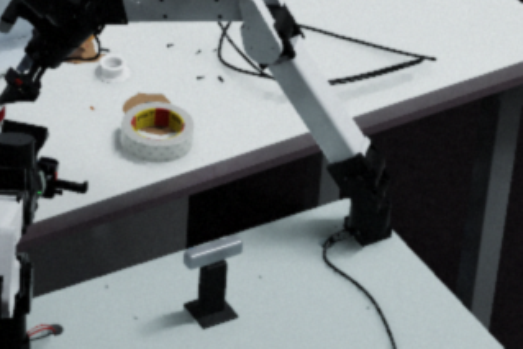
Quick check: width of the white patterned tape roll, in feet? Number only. 0.4
